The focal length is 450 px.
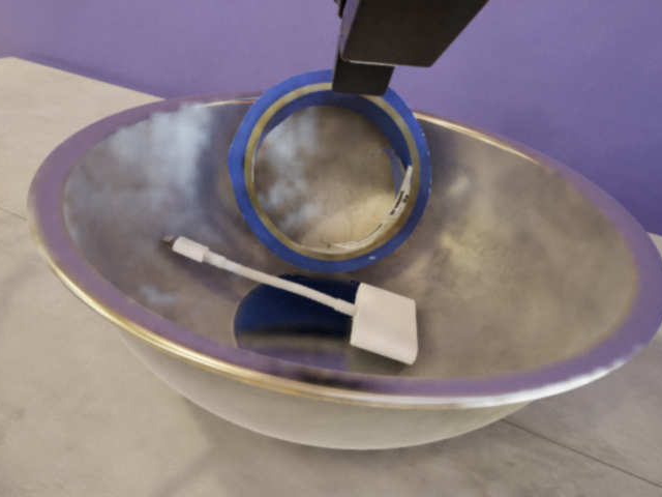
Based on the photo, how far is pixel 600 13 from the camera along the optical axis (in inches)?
11.60

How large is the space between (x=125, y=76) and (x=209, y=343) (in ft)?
1.518

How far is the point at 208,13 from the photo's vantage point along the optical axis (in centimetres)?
39.1

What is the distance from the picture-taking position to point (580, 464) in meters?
0.160

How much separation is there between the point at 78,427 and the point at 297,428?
0.091 m

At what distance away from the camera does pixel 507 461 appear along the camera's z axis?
157mm

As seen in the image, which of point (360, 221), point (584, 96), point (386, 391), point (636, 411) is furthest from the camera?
point (584, 96)

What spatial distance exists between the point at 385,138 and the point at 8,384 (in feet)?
0.656

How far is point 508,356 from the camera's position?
166mm

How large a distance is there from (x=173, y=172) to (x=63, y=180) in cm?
7.5

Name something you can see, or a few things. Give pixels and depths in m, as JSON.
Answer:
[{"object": "white adapter cable", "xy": [387, 333], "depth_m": 0.182}, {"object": "blue tape", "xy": [308, 94], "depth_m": 0.207}]

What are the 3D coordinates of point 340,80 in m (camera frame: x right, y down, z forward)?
(0.004, -0.064, 0.170)

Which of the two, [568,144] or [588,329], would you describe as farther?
[568,144]

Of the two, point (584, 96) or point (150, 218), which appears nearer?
point (150, 218)

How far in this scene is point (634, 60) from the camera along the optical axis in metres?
0.300

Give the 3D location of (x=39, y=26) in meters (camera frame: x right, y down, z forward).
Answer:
(-0.310, -0.236, 0.465)

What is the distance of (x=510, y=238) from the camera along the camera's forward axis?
0.675ft

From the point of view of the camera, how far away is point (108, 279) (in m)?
0.147
